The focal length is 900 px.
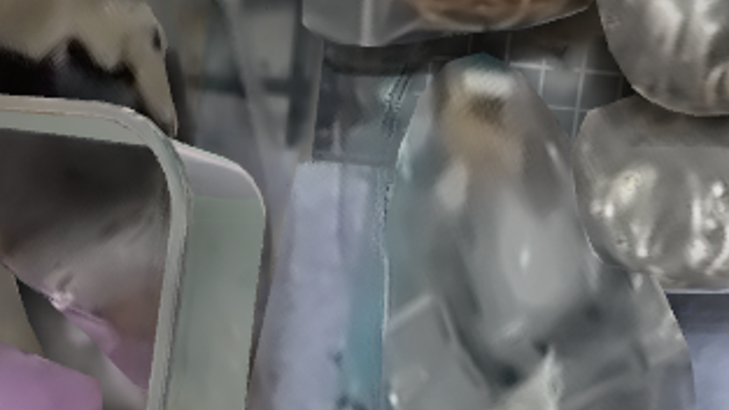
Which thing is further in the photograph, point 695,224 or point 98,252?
point 98,252

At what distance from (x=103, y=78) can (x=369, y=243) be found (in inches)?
3.25

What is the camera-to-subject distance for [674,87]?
0.176m

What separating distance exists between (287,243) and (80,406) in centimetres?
6.8

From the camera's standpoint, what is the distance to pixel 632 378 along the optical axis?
0.199 metres

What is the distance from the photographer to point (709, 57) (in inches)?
6.64

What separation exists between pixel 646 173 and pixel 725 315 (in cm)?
5.0

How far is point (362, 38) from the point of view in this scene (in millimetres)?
230

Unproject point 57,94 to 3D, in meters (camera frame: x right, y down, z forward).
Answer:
(-0.081, -0.029, 0.240)

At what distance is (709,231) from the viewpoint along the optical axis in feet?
0.617

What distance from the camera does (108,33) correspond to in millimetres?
239

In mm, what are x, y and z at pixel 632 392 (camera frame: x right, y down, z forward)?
(60, 42, 200)

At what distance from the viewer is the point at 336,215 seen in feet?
0.798

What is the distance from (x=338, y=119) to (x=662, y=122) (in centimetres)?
8.8

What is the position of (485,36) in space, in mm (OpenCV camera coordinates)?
(31, -43, 234)

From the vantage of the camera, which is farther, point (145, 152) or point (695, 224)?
point (145, 152)

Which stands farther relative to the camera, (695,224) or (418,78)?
(418,78)

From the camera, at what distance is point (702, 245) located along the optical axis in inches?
7.45

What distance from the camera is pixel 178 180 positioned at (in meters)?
0.181

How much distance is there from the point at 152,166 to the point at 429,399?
0.097 m

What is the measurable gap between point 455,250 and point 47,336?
13.1 centimetres
